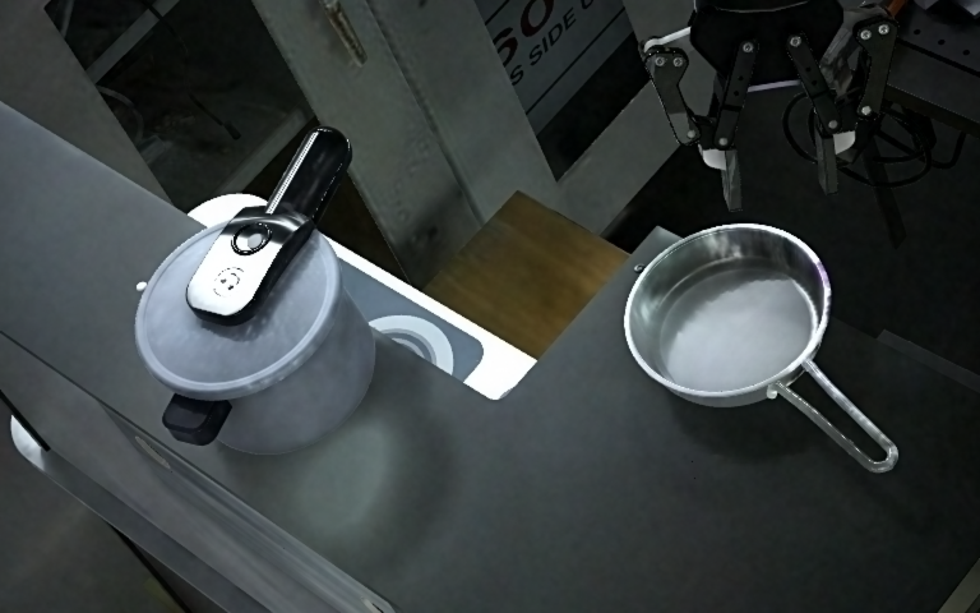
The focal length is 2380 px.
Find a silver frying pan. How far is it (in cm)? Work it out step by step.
Position in the image: (693, 314)
Edges: (753, 403), (812, 250)
Apparent span = √((812 − 753)² + (403 − 250)²) = 164 px
Physical span ≈ 9.8 cm
Distance from the camera = focal length × physical span / apparent span = 2380 × 9.8 / 164 = 142.2 cm
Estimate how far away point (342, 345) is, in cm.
141.4
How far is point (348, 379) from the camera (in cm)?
142.6
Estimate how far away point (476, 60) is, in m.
2.740
